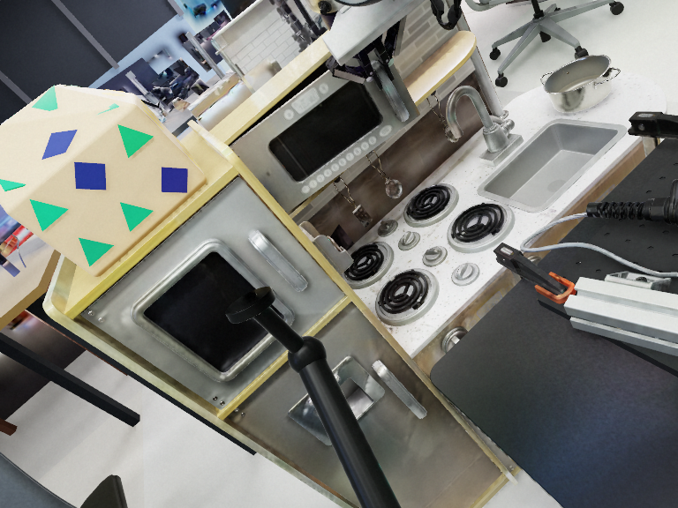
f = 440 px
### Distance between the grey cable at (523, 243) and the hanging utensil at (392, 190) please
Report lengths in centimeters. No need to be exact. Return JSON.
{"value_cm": 50}

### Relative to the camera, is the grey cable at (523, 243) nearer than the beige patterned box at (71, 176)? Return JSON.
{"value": false}

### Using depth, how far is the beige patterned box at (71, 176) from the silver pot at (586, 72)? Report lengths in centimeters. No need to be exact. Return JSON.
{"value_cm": 104}

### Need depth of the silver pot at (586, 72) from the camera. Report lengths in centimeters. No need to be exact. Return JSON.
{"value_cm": 99}

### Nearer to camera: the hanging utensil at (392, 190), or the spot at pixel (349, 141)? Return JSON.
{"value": "spot at pixel (349, 141)"}

